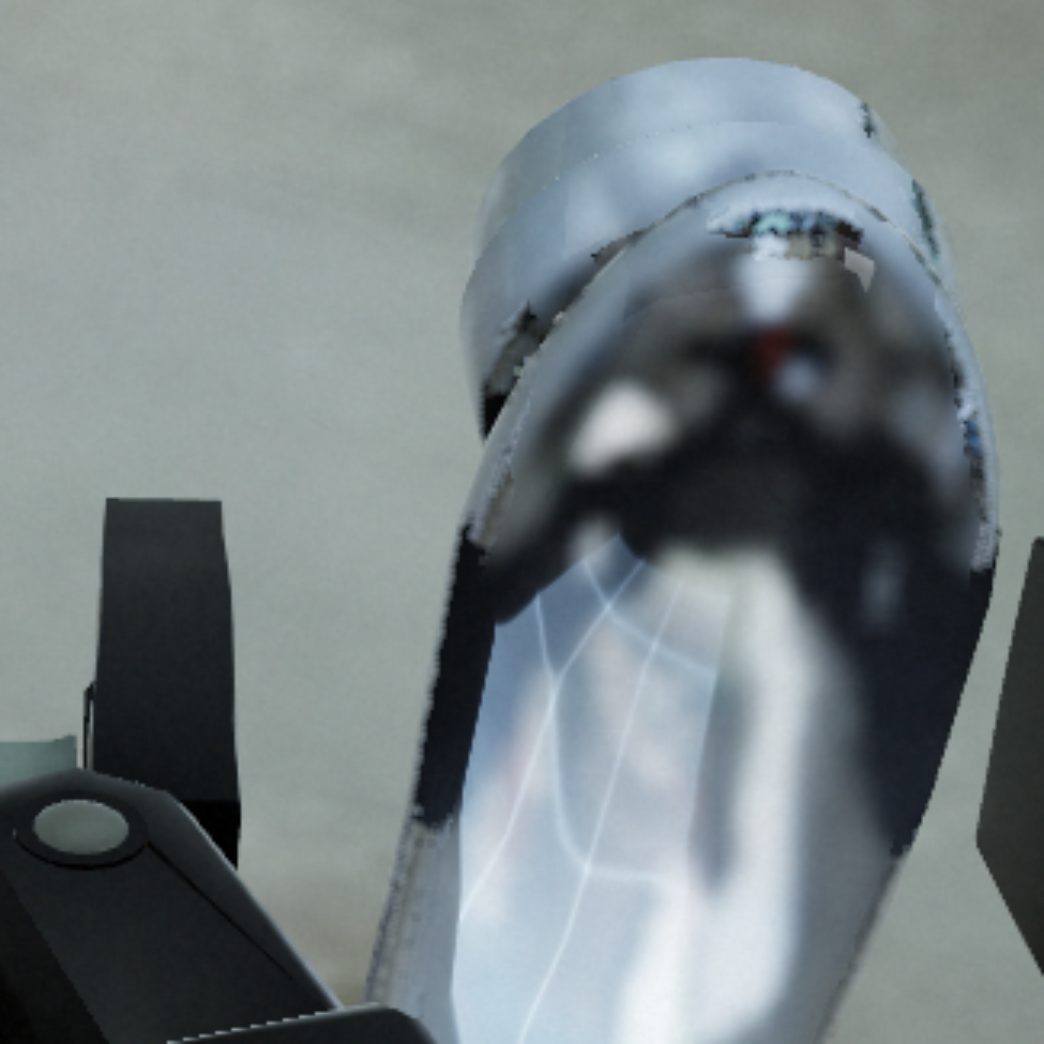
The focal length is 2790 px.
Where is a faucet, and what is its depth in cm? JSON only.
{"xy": [730, 644], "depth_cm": 13.2}
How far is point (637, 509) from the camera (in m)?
0.13
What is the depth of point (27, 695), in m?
0.37
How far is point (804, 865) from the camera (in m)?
0.14
